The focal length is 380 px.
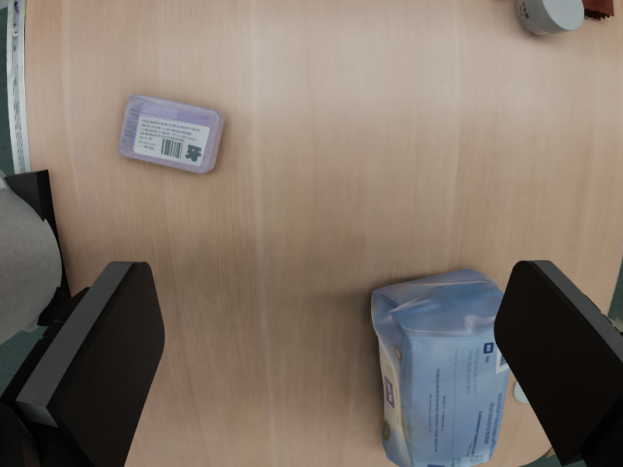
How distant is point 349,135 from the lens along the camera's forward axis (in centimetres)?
32.4

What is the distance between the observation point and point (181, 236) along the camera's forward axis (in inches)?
13.44

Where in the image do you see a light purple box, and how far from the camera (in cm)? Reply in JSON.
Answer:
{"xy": [146, 121], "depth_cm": 28.8}

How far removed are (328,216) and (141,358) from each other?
0.289m

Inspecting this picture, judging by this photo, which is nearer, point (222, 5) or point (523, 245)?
point (222, 5)

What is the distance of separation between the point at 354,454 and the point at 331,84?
17.19 inches

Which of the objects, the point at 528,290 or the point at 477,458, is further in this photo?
the point at 477,458

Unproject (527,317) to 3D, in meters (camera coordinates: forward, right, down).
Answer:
(0.066, 0.043, 0.016)

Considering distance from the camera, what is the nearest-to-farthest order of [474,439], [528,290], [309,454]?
[528,290], [474,439], [309,454]

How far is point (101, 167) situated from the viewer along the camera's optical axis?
12.52 inches

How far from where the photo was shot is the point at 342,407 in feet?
1.337

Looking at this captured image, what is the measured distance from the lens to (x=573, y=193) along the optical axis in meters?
0.347

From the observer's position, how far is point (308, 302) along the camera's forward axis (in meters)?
0.366

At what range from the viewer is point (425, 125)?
12.73 inches

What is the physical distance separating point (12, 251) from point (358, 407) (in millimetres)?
404

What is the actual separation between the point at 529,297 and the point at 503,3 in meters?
0.359

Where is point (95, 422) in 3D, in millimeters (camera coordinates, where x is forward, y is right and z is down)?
(41, -29, 26)

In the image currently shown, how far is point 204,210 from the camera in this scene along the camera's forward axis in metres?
0.336
